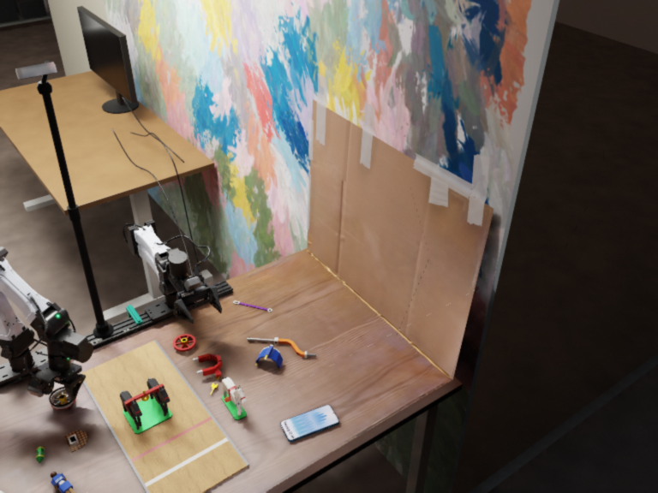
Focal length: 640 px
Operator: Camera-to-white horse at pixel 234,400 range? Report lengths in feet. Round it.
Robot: 6
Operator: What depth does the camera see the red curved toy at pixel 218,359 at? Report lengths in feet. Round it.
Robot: 6
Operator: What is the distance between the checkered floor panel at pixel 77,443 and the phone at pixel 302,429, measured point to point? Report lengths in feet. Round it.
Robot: 2
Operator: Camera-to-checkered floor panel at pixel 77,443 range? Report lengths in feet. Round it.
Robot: 6
